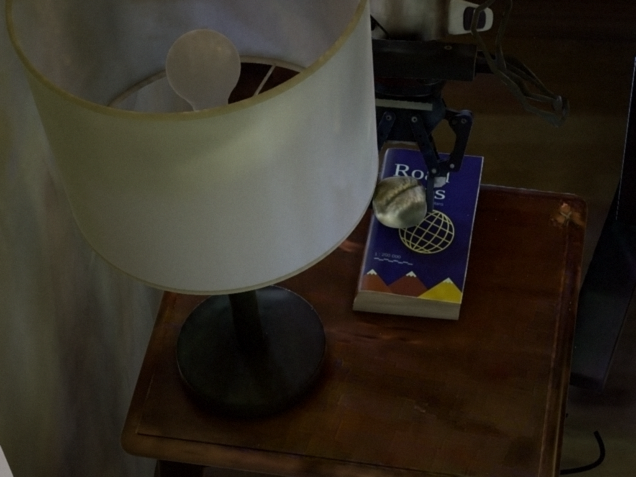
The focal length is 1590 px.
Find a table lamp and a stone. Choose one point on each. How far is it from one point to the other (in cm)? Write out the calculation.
Table lamp: pixel (307, 141), depth: about 117.8 cm
Stone: pixel (391, 196), depth: about 159.4 cm
Gap across the image: about 8.7 cm
Depth gap = 159.4 - 117.8 = 41.6 cm
Total distance = sqrt(gap across the image^2 + depth gap^2) = sqrt(8.7^2 + 41.6^2) = 42.5 cm
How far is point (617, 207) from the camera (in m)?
2.18
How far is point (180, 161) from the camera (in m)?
1.15
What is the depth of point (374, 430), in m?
1.51
